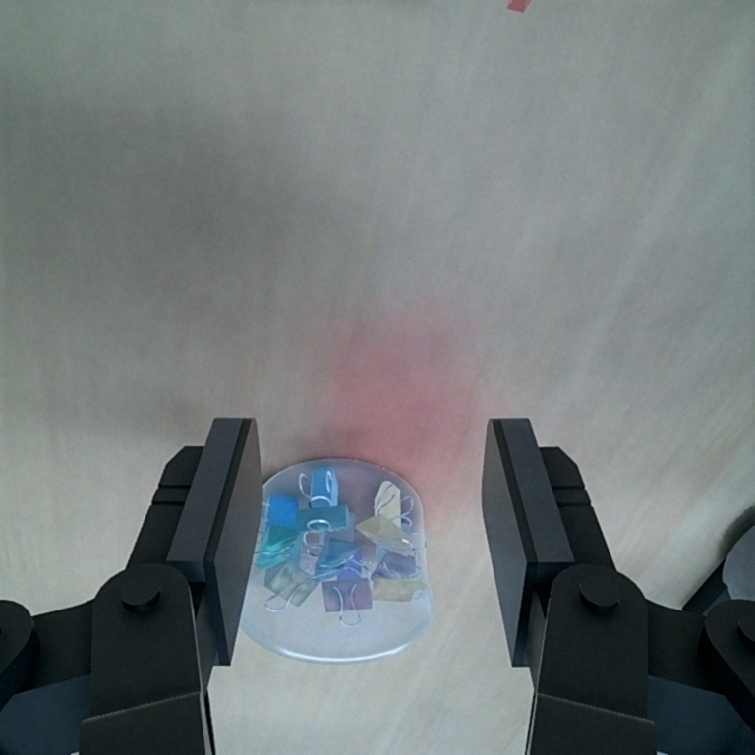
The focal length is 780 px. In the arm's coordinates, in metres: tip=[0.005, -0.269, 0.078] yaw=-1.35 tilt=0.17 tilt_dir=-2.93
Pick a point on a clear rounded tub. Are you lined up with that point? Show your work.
Clear rounded tub: at (359, 519)
Going straight down, the gripper lands at: (375, 85)
Error right in the picture ~ -0.008 m
Error up in the picture ~ -0.191 m
Picture right, in the arm's axes = (cos(yaw), sin(yaw)) = (cos(-1.35), sin(-1.35)) = (0.219, -0.976)
Picture up, in the arm's axes = (-sin(yaw), cos(yaw)) = (0.976, 0.219)
Move = error right * picture right + error up * picture up = -0.008 * (0.219, -0.976) + (-0.191) * (0.976, 0.219) = (-0.188, -0.034) m
Target = tip + move = (0.005, -0.269) + (-0.188, -0.034) = (-0.183, -0.303) m
Length of the move = sqrt((-0.188)**2 + (-0.034)**2) = 0.191 m
Lined up (within 0.02 m)? 0.191 >= 0.02, so no
